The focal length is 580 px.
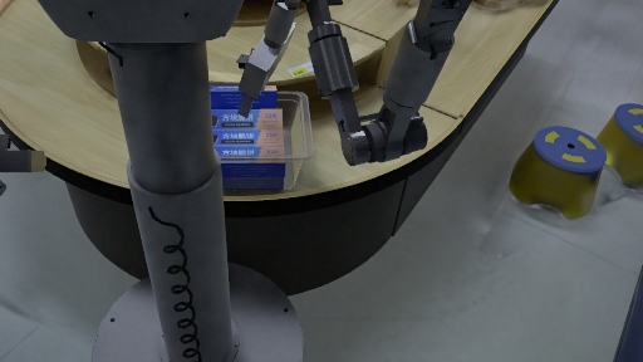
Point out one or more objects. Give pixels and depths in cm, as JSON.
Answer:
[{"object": "clear plastic bin", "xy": [299, 117], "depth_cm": 142.1}]

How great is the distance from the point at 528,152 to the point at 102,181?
5.140 feet

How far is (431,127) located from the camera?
5.240 ft

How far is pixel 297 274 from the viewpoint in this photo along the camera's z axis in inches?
70.71

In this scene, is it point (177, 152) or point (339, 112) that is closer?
point (177, 152)

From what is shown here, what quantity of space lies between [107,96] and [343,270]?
90.2 cm

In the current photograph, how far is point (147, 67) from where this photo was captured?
780mm

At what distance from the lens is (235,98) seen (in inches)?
54.69

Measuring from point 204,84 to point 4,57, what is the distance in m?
1.129

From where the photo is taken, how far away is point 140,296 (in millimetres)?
1506

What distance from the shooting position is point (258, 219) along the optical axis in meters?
1.571

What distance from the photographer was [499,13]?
209.5cm

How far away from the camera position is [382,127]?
101.2cm

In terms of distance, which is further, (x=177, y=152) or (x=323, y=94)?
(x=323, y=94)

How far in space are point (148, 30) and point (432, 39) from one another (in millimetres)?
380

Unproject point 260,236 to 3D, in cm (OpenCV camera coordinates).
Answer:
(-17.0, 15.6, 162.5)

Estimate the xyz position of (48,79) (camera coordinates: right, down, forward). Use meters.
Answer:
(-0.762, -0.282, 1.622)

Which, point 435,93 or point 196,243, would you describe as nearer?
point 196,243
